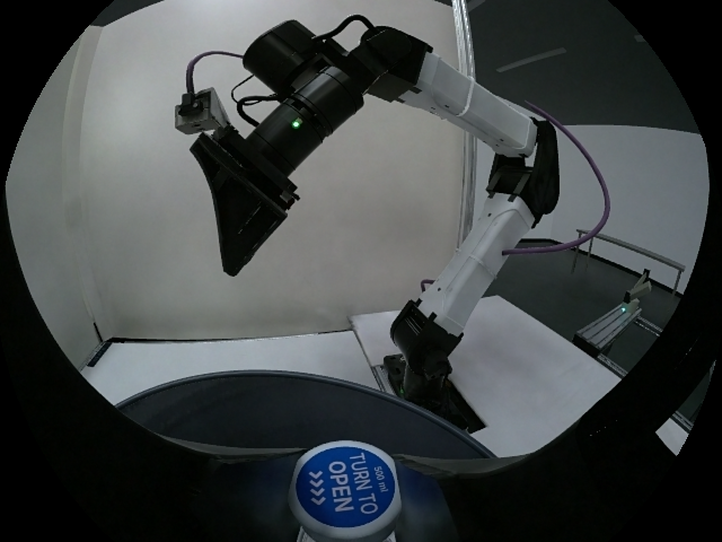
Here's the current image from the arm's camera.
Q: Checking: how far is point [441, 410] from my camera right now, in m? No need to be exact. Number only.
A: 0.33
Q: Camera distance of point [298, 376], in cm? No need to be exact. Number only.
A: 11
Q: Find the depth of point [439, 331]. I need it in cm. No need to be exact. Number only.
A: 29
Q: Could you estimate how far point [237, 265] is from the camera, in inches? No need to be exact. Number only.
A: 8
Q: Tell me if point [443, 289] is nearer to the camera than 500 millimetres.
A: Yes.
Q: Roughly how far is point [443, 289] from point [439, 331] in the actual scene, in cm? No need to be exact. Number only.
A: 5
